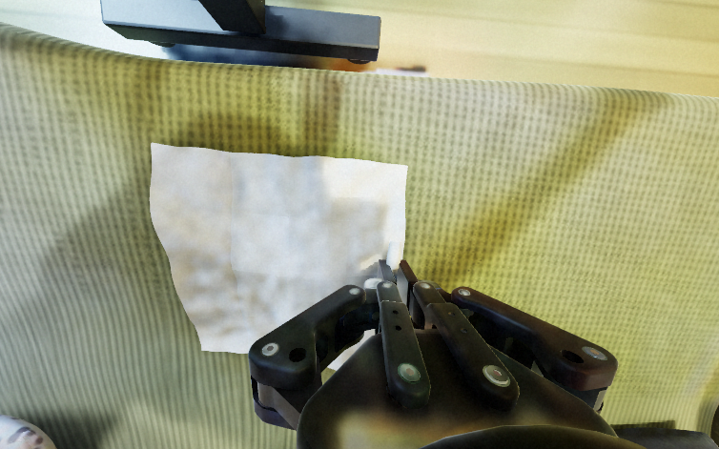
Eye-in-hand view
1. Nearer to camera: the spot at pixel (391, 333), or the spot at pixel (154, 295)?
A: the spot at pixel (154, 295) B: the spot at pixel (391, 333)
B
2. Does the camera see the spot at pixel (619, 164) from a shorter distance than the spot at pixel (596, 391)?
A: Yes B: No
B
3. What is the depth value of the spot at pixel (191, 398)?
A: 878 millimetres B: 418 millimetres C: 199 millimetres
C
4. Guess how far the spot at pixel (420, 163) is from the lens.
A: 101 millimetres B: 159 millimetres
B
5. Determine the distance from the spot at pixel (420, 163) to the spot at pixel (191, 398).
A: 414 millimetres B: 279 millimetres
B
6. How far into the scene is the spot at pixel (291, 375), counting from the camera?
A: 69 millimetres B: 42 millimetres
A
